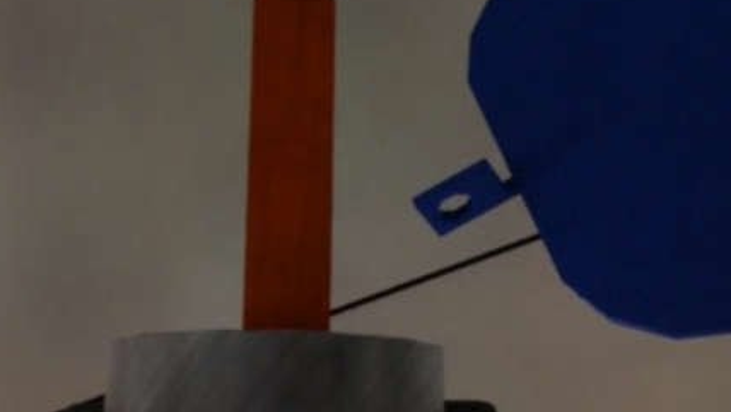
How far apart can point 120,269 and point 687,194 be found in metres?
0.499

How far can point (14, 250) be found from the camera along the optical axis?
77.5 cm

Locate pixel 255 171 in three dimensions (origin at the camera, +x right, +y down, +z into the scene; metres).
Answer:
(-0.018, -0.006, 0.202)

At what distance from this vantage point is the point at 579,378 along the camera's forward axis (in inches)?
26.17

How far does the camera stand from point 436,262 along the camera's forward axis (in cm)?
71.4

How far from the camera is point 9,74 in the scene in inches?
33.34

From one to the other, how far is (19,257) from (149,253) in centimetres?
8.7

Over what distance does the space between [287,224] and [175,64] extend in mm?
641

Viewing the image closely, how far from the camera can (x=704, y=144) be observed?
0.318 meters

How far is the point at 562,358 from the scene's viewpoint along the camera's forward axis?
0.672 meters

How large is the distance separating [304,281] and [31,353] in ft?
1.891

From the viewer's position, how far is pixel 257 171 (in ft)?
0.663

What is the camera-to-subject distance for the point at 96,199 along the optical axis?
0.782 m

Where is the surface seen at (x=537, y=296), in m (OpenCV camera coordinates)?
(0.096, 0.051, 0.692)

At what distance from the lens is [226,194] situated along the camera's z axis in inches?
30.12

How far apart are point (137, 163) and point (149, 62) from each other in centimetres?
7.9

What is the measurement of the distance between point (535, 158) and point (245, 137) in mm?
460

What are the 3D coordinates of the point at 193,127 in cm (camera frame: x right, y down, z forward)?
(-11.1, -5.1, 79.5)
